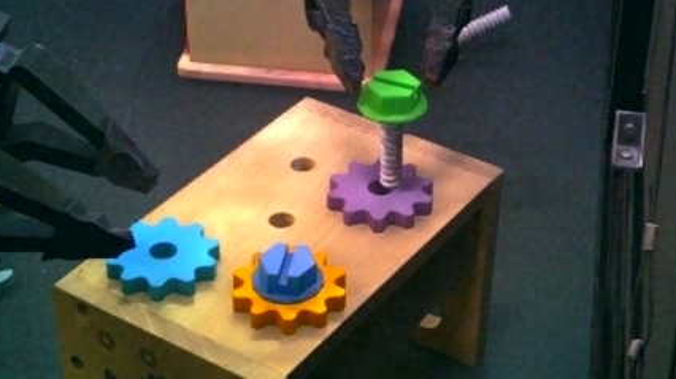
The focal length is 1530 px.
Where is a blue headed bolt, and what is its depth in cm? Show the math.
Pixel: (289, 281)
Endpoints: (252, 273), (323, 273)
Span in pixels = 323 - 252 = 71 px
Real span: about 3.3 cm
Distance from the camera = focal length * real span / span in pixels = 1530 * 3.3 / 71 = 71.1 cm
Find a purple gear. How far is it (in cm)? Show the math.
Pixel: (365, 208)
Endpoints: (327, 195), (431, 195)
Span in pixels = 431 - 327 = 104 px
Real span: about 5.2 cm
Distance from the camera = focal length * real span / span in pixels = 1530 * 5.2 / 104 = 76.5 cm
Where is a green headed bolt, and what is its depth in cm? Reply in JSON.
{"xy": [405, 99], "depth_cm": 72.5}
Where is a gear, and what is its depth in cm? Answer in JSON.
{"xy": [329, 298], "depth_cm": 69.3}
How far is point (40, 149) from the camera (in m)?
0.68
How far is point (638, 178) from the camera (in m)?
1.02
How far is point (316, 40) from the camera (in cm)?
108.8
